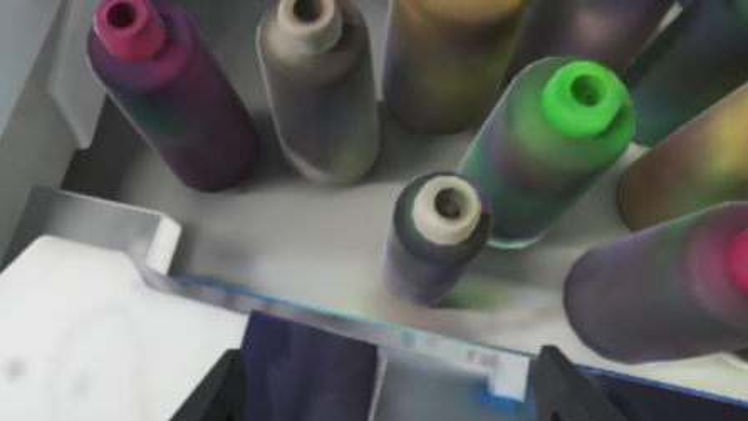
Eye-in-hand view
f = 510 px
the thread spool at x=156, y=46 side-to-side offset from the fingertips	3.6 inches left
forward distance from fingertips along the gripper's pointing direction to pixel x=4, y=67	6.4 inches
Euclidean distance to the thread cone at x=705, y=275 from fingertips	5.3 inches
the thread spool at x=156, y=46 depth along approach from fingertips	5.1 inches
forward distance from fingertips along the gripper's pointing direction to pixel x=91, y=109	8.5 inches
